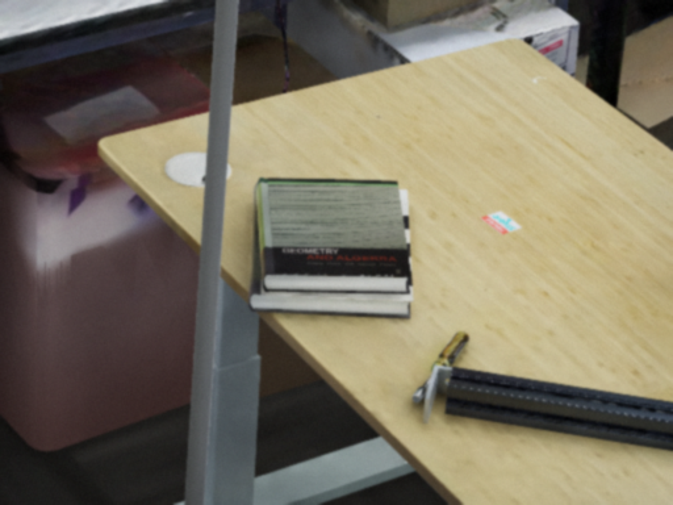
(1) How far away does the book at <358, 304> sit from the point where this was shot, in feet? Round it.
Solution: Roughly 11 feet.
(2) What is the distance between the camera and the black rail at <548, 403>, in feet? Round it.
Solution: That's 10 feet.
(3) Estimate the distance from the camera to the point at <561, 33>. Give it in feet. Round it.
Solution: It's roughly 14 feet from the lens.
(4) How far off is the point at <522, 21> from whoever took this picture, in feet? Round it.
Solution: Close to 14 feet.
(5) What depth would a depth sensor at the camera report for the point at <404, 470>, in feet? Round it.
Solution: Roughly 14 feet from the viewpoint.
